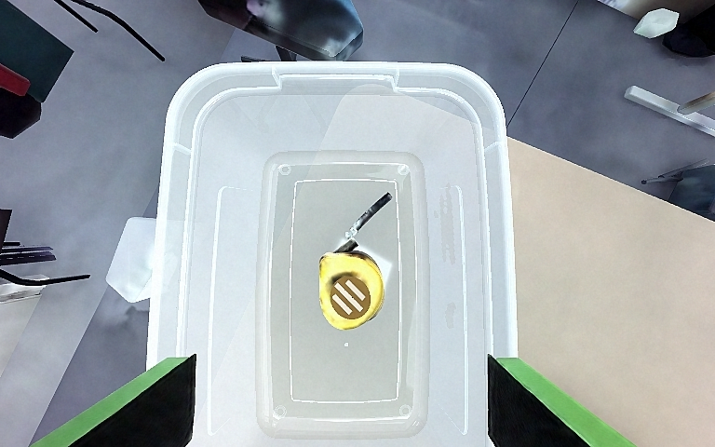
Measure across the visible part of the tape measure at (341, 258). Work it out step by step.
Actual size ≈ 5.1 cm
Edge pixels: (321, 257), (375, 261)
Apparent size = √((375 − 321)² + (261 − 257)²) = 54 px
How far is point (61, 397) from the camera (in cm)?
107.9
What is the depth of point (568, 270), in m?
0.24
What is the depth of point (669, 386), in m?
0.23
